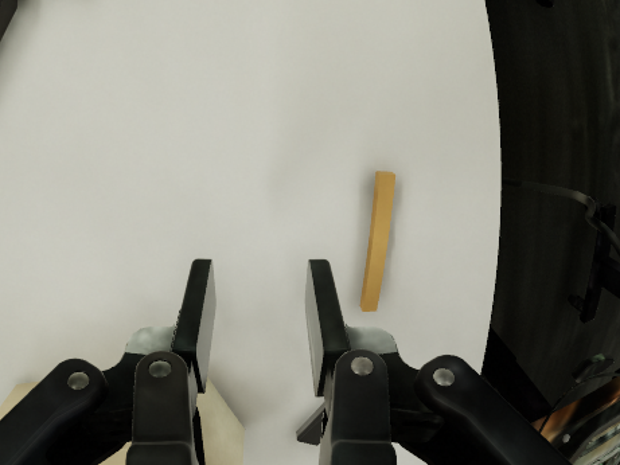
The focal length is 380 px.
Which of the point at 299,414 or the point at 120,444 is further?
the point at 299,414

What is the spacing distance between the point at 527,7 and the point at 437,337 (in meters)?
1.072

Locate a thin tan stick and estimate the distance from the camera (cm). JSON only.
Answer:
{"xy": [373, 286], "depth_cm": 16.4}

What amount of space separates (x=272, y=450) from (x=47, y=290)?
161 millimetres

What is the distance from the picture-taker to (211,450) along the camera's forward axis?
0.150 metres

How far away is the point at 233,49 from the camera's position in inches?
4.98

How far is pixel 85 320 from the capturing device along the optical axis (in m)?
0.163

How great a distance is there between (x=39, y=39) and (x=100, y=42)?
3.0 centimetres

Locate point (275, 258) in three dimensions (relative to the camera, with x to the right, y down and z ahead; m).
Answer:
(-0.015, 0.011, 0.160)

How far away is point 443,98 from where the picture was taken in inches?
5.65

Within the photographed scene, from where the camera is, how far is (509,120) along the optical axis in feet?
3.047

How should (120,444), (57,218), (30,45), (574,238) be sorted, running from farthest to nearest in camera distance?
(574,238), (57,218), (30,45), (120,444)

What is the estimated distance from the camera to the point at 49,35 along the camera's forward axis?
0.112 m

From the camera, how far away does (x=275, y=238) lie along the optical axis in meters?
0.157

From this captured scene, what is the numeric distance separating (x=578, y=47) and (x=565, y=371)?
133.8cm

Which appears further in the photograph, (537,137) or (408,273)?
(537,137)

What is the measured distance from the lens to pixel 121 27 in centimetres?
11.7

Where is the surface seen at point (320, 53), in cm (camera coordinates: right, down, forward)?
(0.5, -6.7, 13.1)
